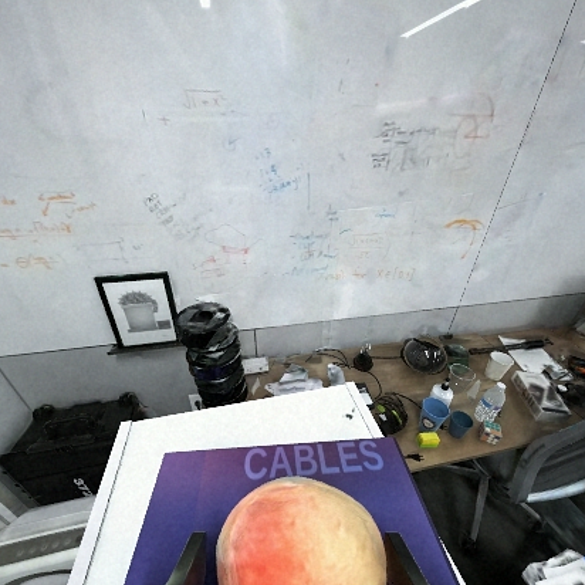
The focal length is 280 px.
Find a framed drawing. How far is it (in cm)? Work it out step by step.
Position in the image: (152, 317)
Edges: (106, 313), (175, 305)
Size in pixels = √((175 - 106)² + (313 - 305)²) = 69 px
Real size ≈ 26.6 cm
Depth = focal length × real size / size in pixels = 280 × 26.6 / 69 = 107.9 cm
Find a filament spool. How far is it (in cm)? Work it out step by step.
Position in the image: (208, 318)
Edges: (175, 325), (231, 325)
Size in pixels = 231 - 175 = 56 px
Real size ≈ 20.8 cm
Depth = focal length × real size / size in pixels = 280 × 20.8 / 56 = 104.0 cm
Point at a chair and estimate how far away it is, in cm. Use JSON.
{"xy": [551, 467], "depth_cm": 104.2}
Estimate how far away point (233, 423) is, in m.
0.35
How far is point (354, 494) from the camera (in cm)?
18.2
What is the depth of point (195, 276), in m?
1.12
